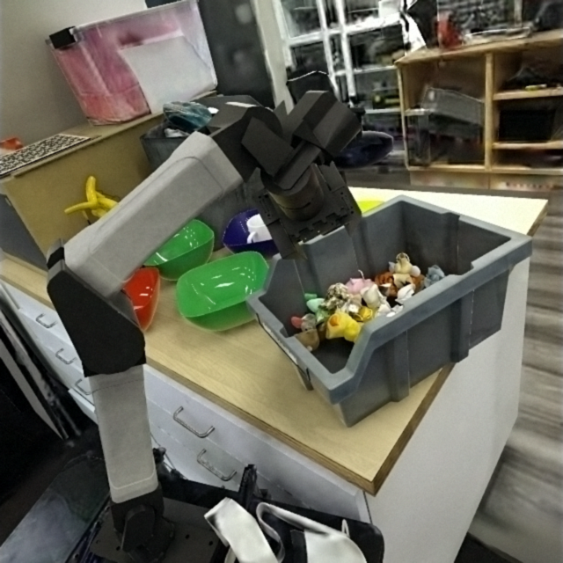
The z-distance from the camera to the cloudy tub at (110, 54) is 1220 mm.
Measured from the camera, the chequered board at (32, 156) is 1177 mm away.
The white headgear at (249, 548) is at a depth of 478 mm.
In this image, the depth of the yellow toy chick at (343, 325) is roughly 695 mm.
For the camouflage plush toy at (335, 299) versus the spot at pixel (254, 139), the deeper object is the camouflage plush toy at (335, 299).
